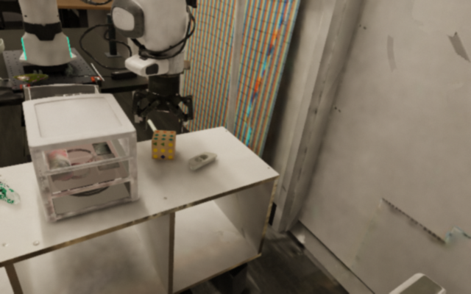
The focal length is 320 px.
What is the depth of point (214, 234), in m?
1.061
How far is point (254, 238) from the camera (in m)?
1.009
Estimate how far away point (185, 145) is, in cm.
93.3
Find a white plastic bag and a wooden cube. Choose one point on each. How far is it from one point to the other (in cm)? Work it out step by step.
White plastic bag: pixel (15, 196), depth ~ 64.4 cm
Wooden cube: pixel (161, 137), depth ~ 84.1 cm
Offset in the image plane ~ 27.5 cm
Depth offset = 84.1 - 64.4 = 19.7 cm
Distance = sqrt(offset in the image plane**2 + depth offset**2) = sqrt(27.5**2 + 19.7**2) = 33.8 cm
